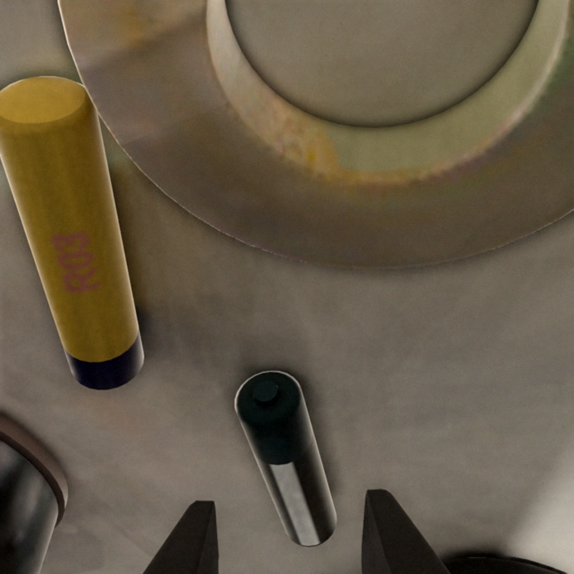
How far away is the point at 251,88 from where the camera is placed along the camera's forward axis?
62mm

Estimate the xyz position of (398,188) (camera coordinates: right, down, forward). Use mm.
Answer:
(10, -9, 61)

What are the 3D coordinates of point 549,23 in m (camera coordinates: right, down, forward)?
(0.021, -0.021, 0.054)

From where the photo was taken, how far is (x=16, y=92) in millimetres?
63

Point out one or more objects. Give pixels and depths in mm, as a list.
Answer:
- yellow battery (35, 117): 60 mm
- dark battery (295, 481): 103 mm

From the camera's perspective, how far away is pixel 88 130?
0.063 m

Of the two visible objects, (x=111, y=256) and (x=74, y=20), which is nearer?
(x=74, y=20)

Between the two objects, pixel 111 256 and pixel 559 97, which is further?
pixel 111 256

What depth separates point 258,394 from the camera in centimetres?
9.4

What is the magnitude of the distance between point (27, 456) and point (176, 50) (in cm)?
8.7

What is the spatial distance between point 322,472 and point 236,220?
5.8 cm

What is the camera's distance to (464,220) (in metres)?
0.063

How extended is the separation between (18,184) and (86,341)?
0.023 metres

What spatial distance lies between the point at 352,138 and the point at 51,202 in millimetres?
30

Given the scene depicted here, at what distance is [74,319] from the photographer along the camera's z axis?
78 millimetres

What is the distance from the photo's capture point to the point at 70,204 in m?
0.066

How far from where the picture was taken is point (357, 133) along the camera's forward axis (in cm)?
6.6
